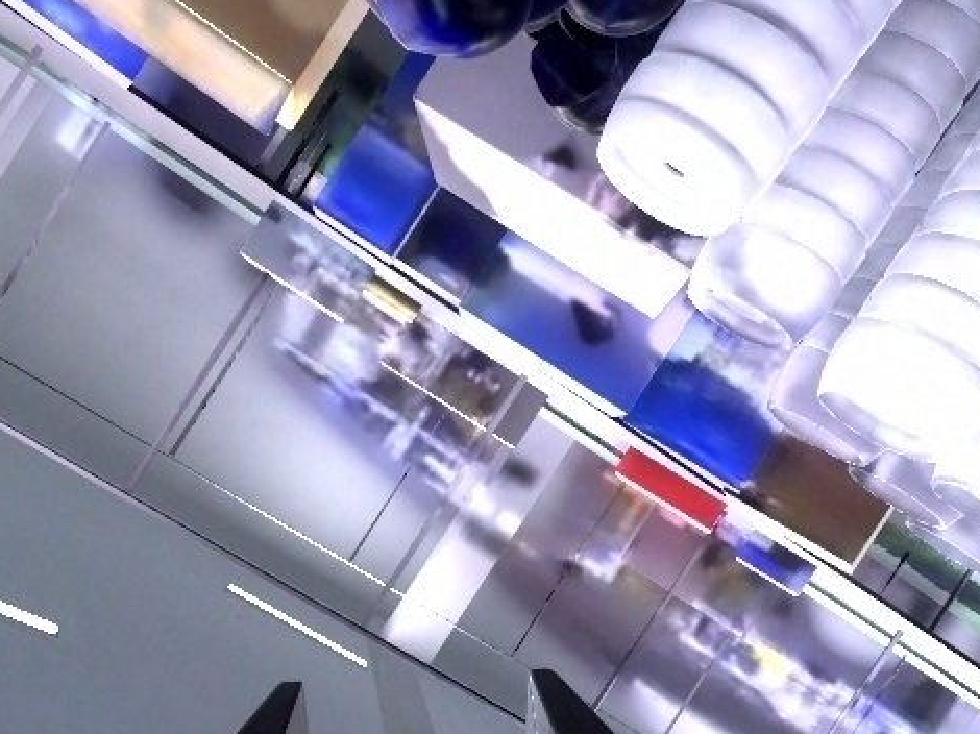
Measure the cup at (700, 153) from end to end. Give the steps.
True size ~ 10.4 cm
Edge pixels: (617, 98), (762, 195)
Size in pixels = sqrt((762 - 617)**2 + (195 - 98)**2) = 174 px
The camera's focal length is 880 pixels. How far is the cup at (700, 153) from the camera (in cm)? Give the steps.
Distance = focal length * true size / size in pixels = 880 * 10.4 / 174 = 52.6 cm
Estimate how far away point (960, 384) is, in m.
0.56
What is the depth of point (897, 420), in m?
0.63
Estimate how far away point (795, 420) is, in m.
0.79
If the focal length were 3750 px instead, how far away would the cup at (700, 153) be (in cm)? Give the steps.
Distance = focal length * true size / size in pixels = 3750 * 10.4 / 174 = 224.1 cm
